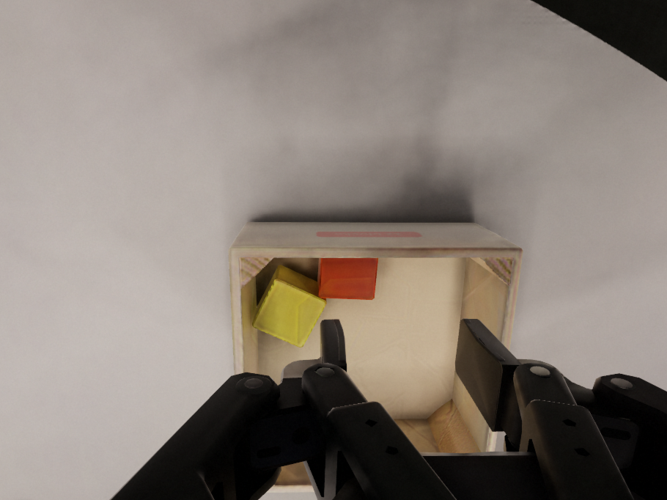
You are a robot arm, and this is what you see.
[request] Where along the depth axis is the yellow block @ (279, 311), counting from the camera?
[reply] The image puts the yellow block @ (279, 311) at a depth of 23.8 cm.
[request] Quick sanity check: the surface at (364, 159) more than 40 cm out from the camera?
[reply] no
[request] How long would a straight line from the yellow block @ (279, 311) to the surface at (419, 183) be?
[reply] The distance from the yellow block @ (279, 311) to the surface at (419, 183) is 10.5 cm.
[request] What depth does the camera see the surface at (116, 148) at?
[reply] Looking through the camera, the surface at (116, 148) is about 24.4 cm away.
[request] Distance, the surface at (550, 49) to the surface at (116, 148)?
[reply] distance from the surface at (550, 49) to the surface at (116, 148) is roughly 23.4 cm
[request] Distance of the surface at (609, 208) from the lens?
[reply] In this image, the depth of the surface at (609, 208) is roughly 26.8 cm.
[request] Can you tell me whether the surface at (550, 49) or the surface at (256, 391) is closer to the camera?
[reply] Of the surface at (550, 49) and the surface at (256, 391), the one in front from the camera's view is the surface at (256, 391).
